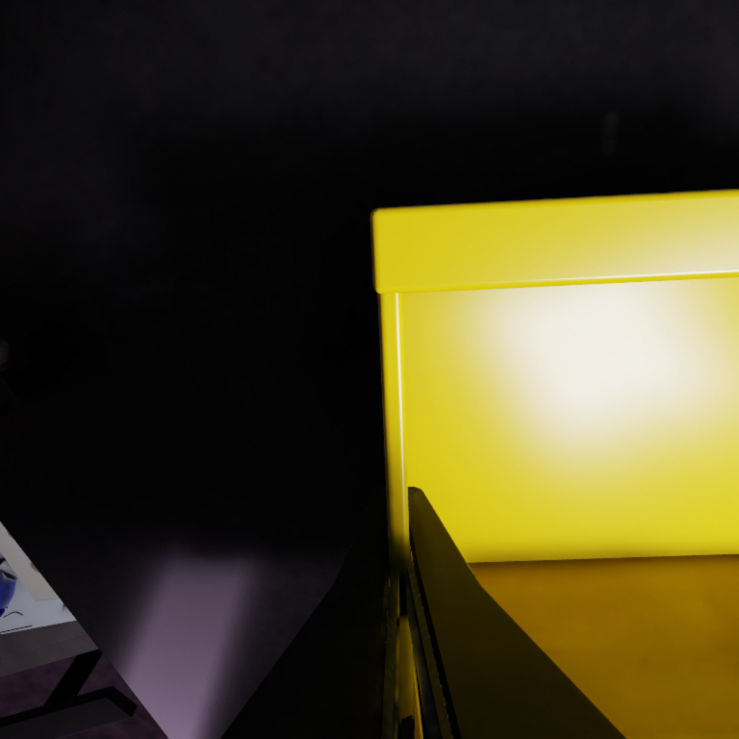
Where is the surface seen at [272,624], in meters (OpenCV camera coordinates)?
(-0.040, 0.104, 0.180)

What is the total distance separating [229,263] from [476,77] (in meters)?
0.085

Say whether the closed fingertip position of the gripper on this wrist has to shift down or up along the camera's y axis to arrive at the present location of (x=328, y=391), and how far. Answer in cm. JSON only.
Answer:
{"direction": "up", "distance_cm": 2.4}

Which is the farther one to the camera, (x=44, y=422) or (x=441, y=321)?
(x=44, y=422)

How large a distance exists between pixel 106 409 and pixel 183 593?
0.082 m

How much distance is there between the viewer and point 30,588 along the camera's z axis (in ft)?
1.261

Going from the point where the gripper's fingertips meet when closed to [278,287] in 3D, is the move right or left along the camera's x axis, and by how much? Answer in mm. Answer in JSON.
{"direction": "left", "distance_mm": 33}

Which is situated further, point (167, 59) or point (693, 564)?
point (693, 564)

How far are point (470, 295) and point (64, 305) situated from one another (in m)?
0.124

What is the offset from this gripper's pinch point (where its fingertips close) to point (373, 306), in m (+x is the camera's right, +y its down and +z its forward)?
(-0.004, -0.050, 0.042)

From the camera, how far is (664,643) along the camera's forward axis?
0.118 metres

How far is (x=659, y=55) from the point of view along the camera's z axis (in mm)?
114

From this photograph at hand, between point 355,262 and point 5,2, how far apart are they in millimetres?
109

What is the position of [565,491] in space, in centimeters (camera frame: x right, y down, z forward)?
(6.4, 4.0, 14.3)

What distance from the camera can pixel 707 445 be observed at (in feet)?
0.455

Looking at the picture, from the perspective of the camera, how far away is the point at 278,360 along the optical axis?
0.142 meters

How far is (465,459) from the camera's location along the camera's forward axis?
0.141 meters

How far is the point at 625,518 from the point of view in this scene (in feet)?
0.478

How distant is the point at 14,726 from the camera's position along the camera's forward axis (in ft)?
1.554

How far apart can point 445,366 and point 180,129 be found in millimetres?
100

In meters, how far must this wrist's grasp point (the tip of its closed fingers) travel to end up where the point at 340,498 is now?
0.069

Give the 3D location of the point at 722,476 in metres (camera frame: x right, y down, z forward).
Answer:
(0.113, 0.034, 0.141)

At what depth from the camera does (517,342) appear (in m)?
0.131

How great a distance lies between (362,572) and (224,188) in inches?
4.32

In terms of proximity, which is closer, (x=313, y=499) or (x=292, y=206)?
(x=292, y=206)
